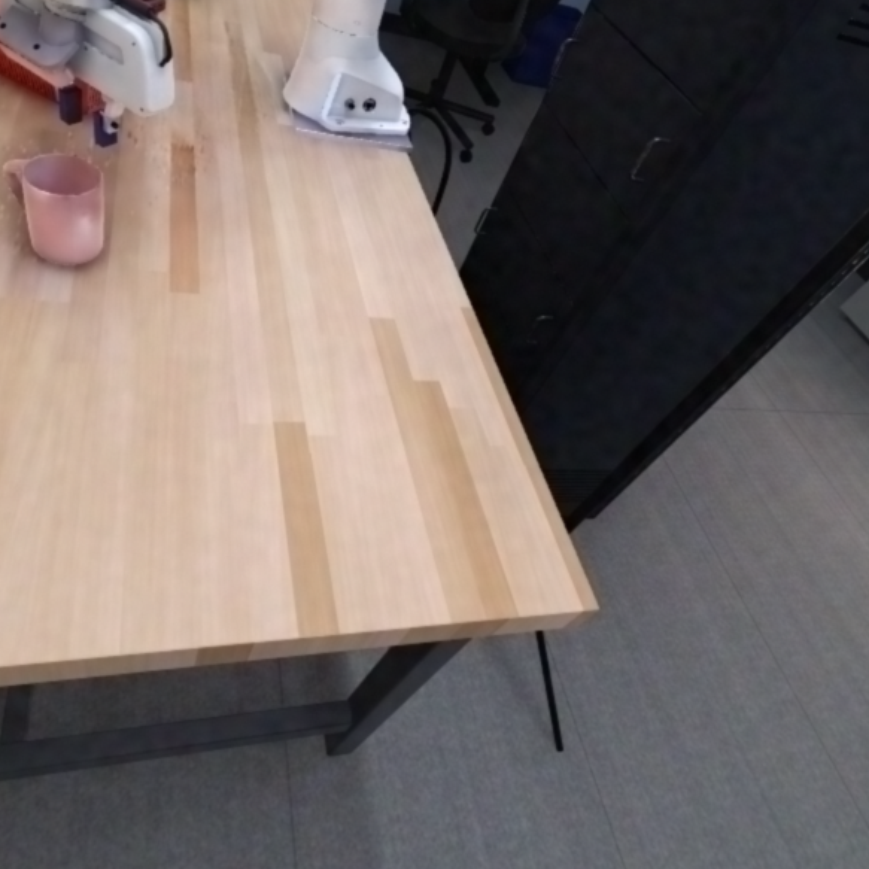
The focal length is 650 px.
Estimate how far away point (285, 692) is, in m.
1.224
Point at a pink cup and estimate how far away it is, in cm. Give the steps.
Pixel: (55, 209)
Edges: (52, 153), (52, 262)
Apparent size = 262 - 153 = 109 px
True size ~ 11.7 cm
Depth = focal length * true size / apparent size = 650 * 11.7 / 109 = 69.8 cm
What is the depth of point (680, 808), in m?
1.269
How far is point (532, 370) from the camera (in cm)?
113.4
